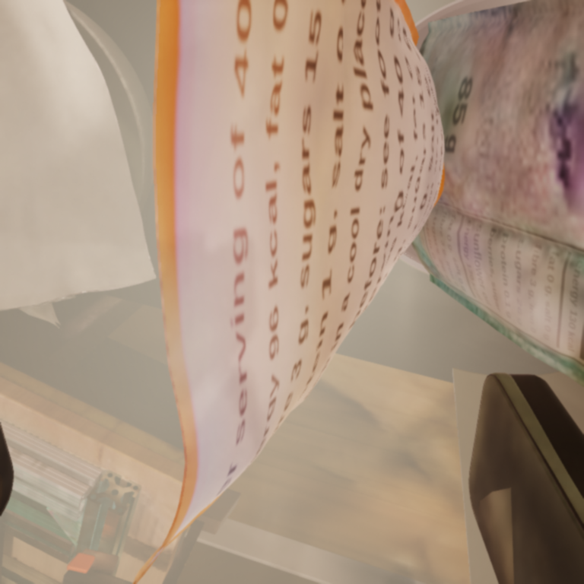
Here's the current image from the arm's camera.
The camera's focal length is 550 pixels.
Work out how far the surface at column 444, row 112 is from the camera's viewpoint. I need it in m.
About 0.240 m.
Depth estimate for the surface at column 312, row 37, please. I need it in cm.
Somewhere near 10.5 cm.
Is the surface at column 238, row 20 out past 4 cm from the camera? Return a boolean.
True
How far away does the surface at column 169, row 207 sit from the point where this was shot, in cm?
The camera is 7.9 cm from the surface at column 169, row 207.
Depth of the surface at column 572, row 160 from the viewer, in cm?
17.9 cm from the camera.
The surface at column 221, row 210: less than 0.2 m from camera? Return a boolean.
True
